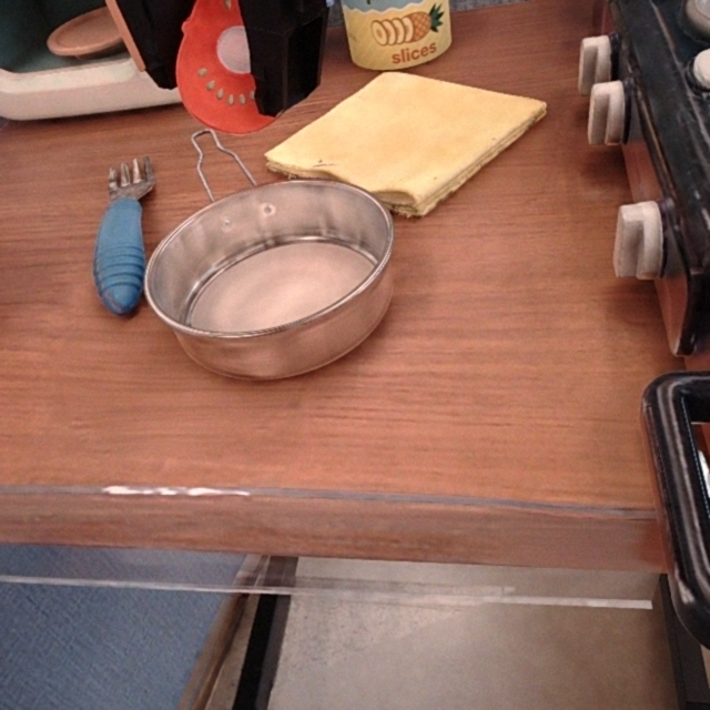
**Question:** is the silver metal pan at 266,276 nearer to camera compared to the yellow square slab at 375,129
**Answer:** Yep

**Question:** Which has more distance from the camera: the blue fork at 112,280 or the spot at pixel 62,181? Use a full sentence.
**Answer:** Of the spot at pixel 62,181 and the blue fork at 112,280, the more distant from the viewpoint is the spot at pixel 62,181.

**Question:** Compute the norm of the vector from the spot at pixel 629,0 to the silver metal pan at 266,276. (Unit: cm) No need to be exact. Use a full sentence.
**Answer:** Measured in 3D, the distance from the spot at pixel 629,0 to the silver metal pan at 266,276 is 22 centimeters.

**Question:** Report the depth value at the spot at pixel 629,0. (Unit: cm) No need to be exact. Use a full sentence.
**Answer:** The spot at pixel 629,0 lies at roughly 32 centimeters from the camera.

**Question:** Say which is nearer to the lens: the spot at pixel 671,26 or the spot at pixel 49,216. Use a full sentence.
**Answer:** In this photo, of the spot at pixel 671,26 and the spot at pixel 49,216, the one closer to the camera is the spot at pixel 671,26.

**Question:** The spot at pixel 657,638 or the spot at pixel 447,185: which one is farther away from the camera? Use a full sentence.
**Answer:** Given the spot at pixel 657,638 and the spot at pixel 447,185, the farther one from the lens is the spot at pixel 657,638.

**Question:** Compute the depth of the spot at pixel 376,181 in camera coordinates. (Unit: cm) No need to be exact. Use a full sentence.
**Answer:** The distance between the lens and the spot at pixel 376,181 is 32 centimeters.

